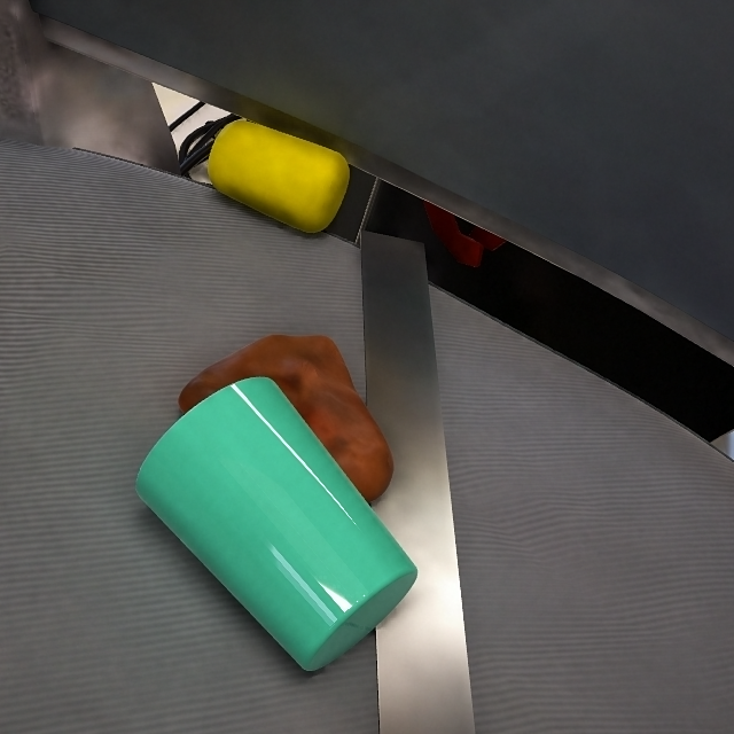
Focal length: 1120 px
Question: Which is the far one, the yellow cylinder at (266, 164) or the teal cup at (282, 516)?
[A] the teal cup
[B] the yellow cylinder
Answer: [B]

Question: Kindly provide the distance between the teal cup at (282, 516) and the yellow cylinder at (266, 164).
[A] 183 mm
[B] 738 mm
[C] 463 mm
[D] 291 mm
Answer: [A]

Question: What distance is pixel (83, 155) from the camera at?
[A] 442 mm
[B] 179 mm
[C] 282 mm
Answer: [A]

